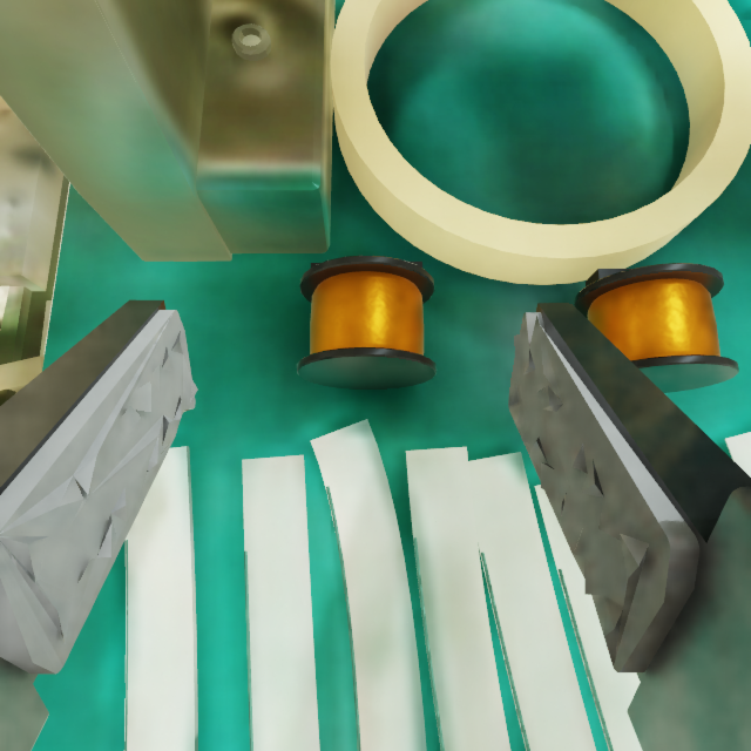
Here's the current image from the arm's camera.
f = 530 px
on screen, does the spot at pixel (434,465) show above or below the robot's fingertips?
The spot at pixel (434,465) appears below the robot's fingertips in the image.
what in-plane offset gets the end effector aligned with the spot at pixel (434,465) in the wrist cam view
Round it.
That's 2 cm to the right and 4 cm down.
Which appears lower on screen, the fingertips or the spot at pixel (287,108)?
The fingertips are lower in the frame.
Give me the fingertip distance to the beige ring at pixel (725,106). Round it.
roughly 12 cm
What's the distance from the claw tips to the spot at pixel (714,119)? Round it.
12 cm away.
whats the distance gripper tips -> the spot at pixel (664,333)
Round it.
I estimate 6 cm.
